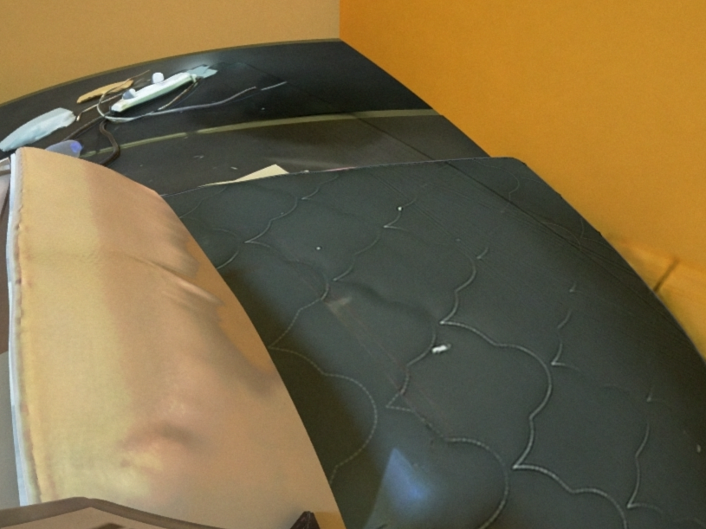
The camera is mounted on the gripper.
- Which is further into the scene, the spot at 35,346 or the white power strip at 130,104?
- The white power strip at 130,104
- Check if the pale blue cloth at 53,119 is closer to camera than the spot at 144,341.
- Nope
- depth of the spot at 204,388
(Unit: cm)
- 14.8 cm
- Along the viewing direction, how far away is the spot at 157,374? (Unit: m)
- 0.137 m
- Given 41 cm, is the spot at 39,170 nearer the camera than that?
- Yep
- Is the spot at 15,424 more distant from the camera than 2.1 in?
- Yep
